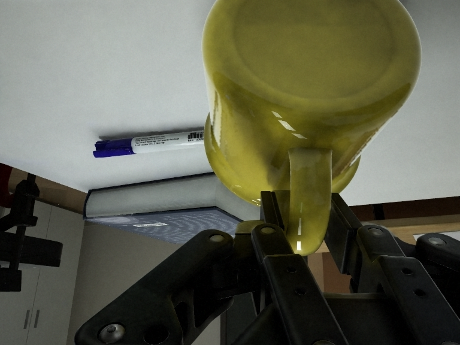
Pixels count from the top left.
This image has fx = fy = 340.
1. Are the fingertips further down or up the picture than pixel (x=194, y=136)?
The fingertips are further down in the picture.
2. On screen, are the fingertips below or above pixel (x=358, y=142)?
In the photo, the fingertips are below pixel (x=358, y=142).
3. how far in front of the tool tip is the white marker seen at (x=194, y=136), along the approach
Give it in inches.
About 5.5 inches.
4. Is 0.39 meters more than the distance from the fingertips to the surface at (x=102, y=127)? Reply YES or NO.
YES
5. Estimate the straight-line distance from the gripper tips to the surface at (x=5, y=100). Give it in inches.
Something like 9.6 inches.
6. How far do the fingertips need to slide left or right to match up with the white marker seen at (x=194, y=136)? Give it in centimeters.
Around 6.7 centimeters to the left.
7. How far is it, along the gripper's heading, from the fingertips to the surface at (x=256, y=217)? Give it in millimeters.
The surface at (x=256, y=217) is 322 millimeters ahead.
